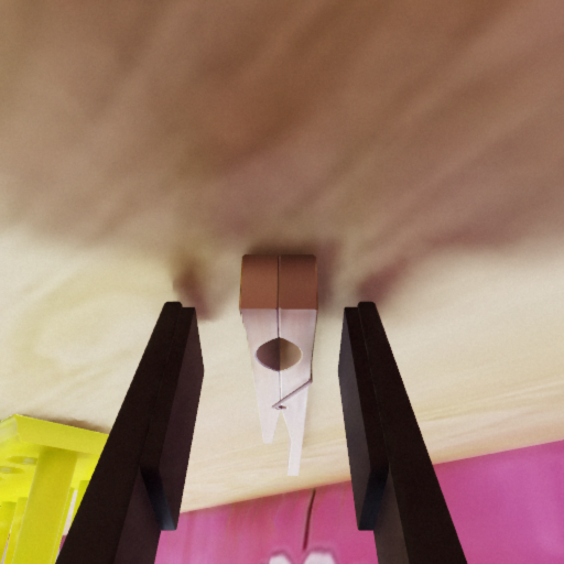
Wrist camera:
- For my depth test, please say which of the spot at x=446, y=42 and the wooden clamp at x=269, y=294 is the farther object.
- The wooden clamp at x=269, y=294
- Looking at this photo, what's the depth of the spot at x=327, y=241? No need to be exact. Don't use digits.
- Ten centimetres
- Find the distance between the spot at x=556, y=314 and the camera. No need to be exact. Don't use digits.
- Twelve centimetres
